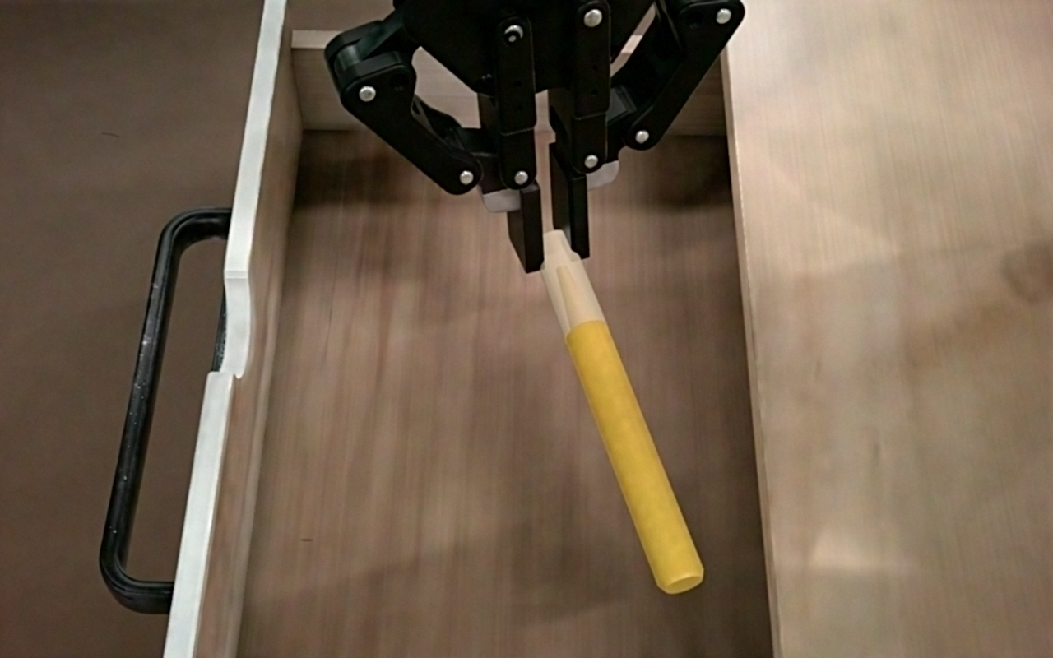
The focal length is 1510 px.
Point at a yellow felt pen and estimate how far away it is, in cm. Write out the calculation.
Pixel: (622, 406)
Edges: (595, 419), (637, 403)
Span in pixels = sqrt((637 - 595)^2 + (419 - 403)^2) = 45 px
Physical span ≈ 1.4 cm
Depth = focal length * physical span / span in pixels = 1510 * 1.4 / 45 = 47.0 cm
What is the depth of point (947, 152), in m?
0.536
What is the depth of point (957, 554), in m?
0.445
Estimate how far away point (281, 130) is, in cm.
59.0
